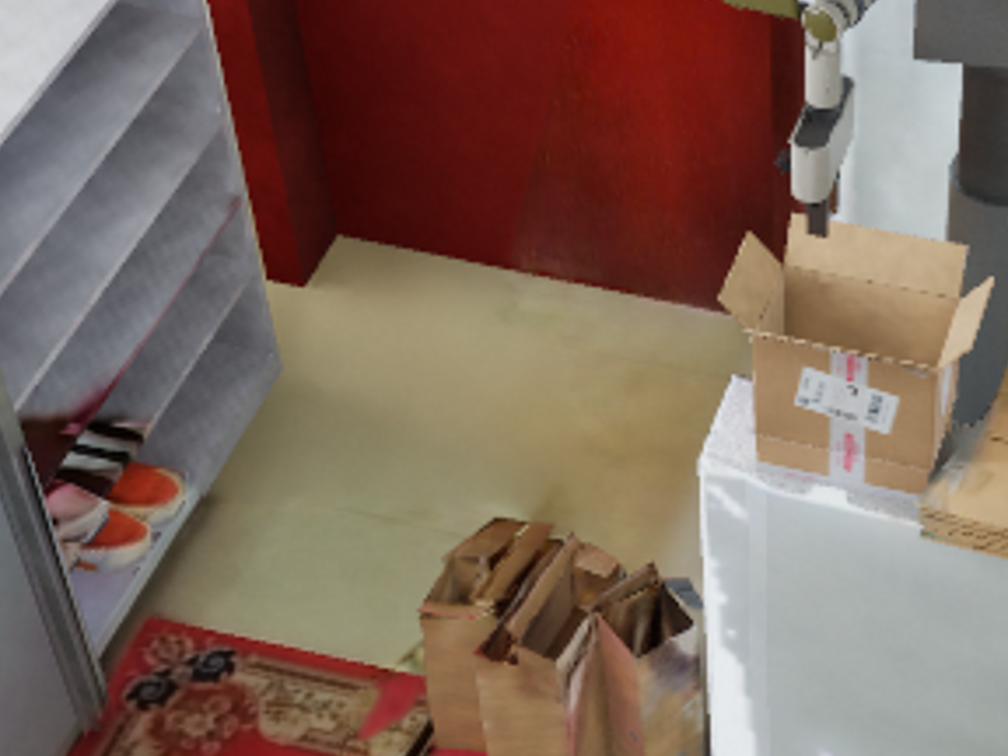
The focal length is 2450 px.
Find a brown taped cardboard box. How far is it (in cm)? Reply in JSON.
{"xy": [817, 393], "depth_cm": 319.0}
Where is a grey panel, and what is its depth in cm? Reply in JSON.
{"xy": [57, 593], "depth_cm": 378.9}
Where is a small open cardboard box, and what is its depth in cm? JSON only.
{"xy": [666, 652], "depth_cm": 370.1}
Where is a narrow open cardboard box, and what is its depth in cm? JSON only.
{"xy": [533, 743], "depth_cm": 383.5}
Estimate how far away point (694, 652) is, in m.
3.746
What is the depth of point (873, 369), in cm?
313.0
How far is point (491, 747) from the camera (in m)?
3.859
